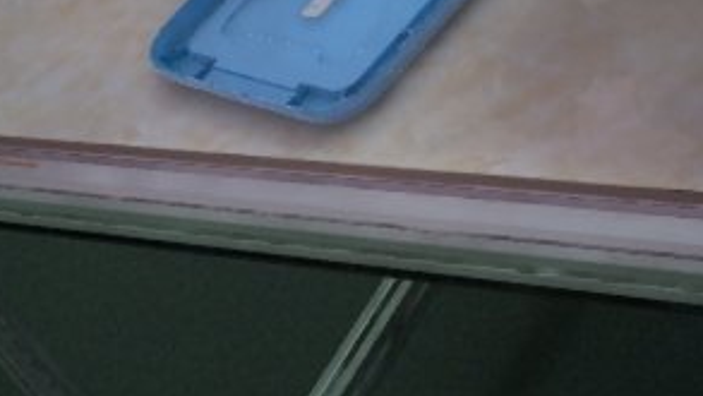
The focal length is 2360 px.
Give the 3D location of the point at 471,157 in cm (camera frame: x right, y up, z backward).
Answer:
(7.6, 2.6, -149.9)

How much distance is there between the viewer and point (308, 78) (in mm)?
1636

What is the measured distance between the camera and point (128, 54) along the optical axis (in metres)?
1.798

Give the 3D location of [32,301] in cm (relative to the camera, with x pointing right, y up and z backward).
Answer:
(-40.8, -13.2, -303.3)

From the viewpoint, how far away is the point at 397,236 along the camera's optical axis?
1500 millimetres

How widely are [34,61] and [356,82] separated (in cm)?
36.0

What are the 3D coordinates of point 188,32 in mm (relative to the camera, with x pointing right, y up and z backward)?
(-122, 124, -1772)

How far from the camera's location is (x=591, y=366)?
244.8 centimetres

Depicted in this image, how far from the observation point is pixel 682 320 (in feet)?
7.969

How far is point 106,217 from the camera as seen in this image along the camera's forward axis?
169.5cm

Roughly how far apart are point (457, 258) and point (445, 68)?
0.509 feet

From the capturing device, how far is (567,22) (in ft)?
5.084

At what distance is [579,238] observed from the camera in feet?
4.634

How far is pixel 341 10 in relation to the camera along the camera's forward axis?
1.681 metres
